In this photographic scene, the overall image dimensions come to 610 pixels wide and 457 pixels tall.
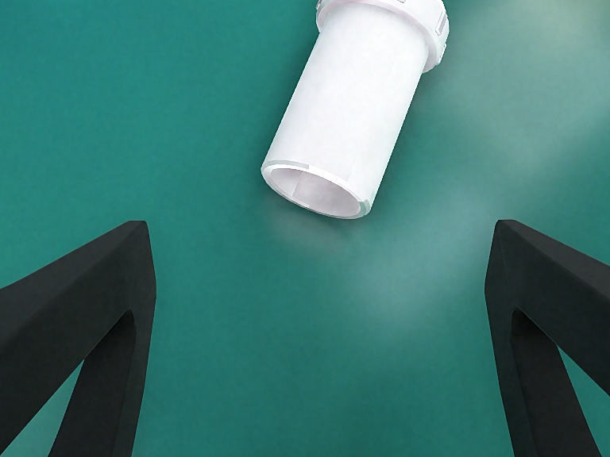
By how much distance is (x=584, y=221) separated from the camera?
0.542ft

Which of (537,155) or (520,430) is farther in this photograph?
(537,155)

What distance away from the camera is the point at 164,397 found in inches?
5.75

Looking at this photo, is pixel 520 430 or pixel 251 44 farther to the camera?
pixel 251 44

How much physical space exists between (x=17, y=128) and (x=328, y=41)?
7.5 centimetres

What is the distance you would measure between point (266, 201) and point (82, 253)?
3.02 inches

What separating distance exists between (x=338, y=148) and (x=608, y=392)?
0.08 meters

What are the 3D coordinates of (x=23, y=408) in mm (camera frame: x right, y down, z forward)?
(-26, 16, 66)

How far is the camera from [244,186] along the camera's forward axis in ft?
0.54

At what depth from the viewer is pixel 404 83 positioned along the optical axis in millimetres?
151

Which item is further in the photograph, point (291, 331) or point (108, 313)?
point (291, 331)

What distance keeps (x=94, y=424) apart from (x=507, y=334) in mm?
58

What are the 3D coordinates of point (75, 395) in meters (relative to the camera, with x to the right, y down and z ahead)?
(-0.031, 0.023, 0.096)

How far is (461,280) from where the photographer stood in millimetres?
158

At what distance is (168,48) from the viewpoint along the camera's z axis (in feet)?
0.58

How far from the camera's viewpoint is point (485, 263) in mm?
160

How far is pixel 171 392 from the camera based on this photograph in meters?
0.15
